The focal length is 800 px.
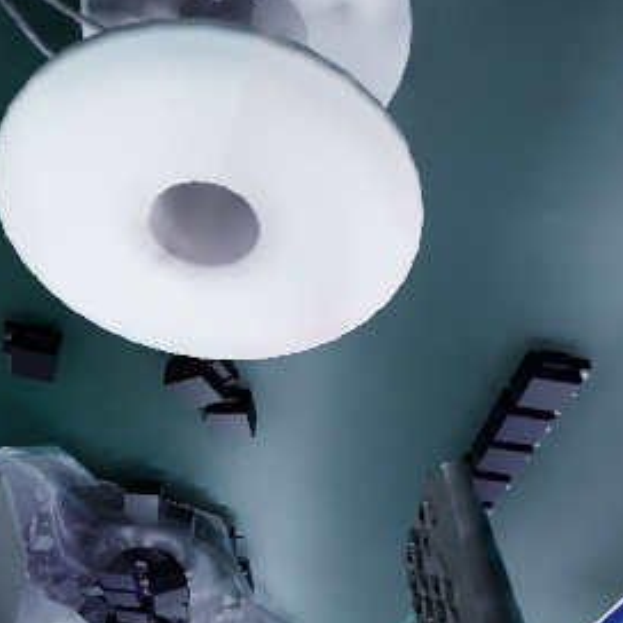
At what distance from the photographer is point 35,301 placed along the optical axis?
238 mm

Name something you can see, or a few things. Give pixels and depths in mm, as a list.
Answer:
- white solder spool (227, 90): 109 mm
- black connector (509, 456): 267 mm

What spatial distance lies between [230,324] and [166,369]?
0.368ft

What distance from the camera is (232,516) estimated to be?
33.4cm

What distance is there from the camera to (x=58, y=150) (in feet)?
0.388

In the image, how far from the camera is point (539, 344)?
24.1 centimetres

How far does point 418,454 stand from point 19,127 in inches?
8.17

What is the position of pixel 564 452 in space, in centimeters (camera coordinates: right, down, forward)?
(8.6, 4.8, 28.2)

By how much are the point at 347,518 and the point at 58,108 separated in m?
0.250

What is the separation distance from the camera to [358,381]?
0.851ft

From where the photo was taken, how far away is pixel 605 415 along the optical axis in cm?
26.5

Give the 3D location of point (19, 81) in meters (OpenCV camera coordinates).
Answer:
(-0.068, -0.054, 0.181)

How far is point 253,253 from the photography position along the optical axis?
0.133 meters

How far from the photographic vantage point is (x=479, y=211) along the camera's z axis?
0.205 m
